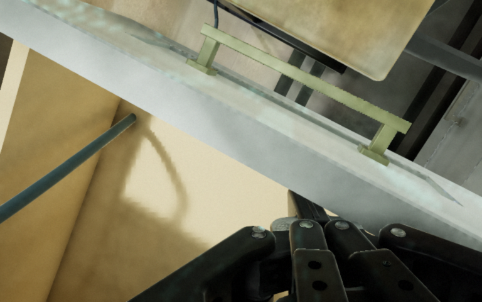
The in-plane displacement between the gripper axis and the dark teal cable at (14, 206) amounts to 16 cm to the left and 1 cm down.
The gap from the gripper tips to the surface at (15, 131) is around 18 cm.
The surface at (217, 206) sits 15 cm from the gripper's fingertips.
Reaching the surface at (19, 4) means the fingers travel 13 cm to the left, 9 cm up and 2 cm forward.
